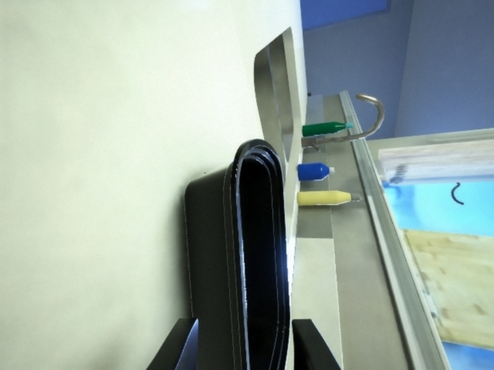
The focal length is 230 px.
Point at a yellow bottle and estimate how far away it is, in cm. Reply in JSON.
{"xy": [335, 198], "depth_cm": 74.3}
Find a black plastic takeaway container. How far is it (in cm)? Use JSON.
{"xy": [227, 280], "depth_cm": 13.9}
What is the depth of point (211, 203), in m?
0.14
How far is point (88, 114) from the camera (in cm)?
9.5
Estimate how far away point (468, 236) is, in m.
0.64
